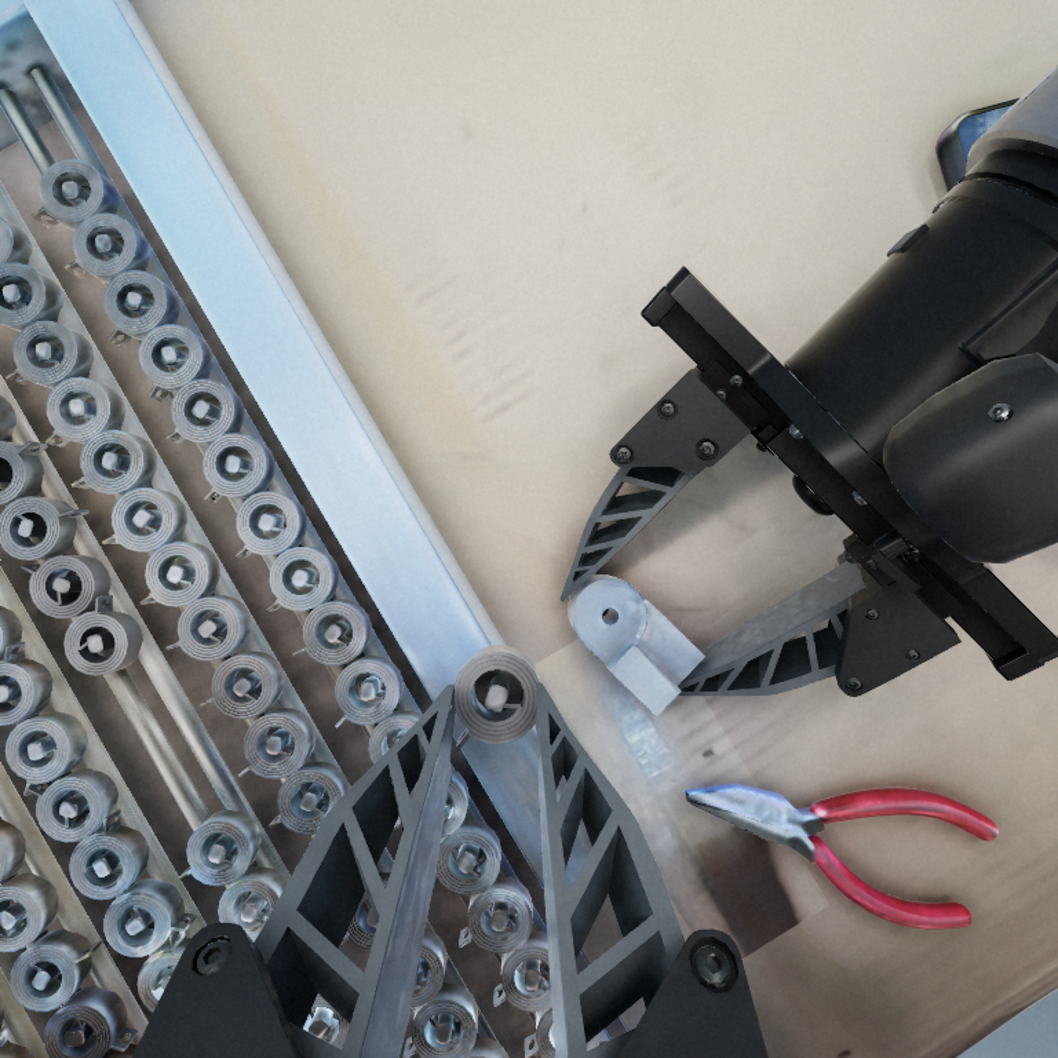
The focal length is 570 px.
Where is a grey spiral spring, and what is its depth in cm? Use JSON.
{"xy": [498, 708], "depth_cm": 13.0}
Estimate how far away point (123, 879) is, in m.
0.19
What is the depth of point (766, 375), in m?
0.14
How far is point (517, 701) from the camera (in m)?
0.13
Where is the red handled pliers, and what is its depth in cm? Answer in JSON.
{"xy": [759, 812], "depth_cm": 20.8}
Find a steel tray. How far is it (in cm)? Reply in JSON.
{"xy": [389, 535], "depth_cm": 18.0}
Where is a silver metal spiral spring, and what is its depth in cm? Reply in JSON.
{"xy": [90, 879], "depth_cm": 18.8}
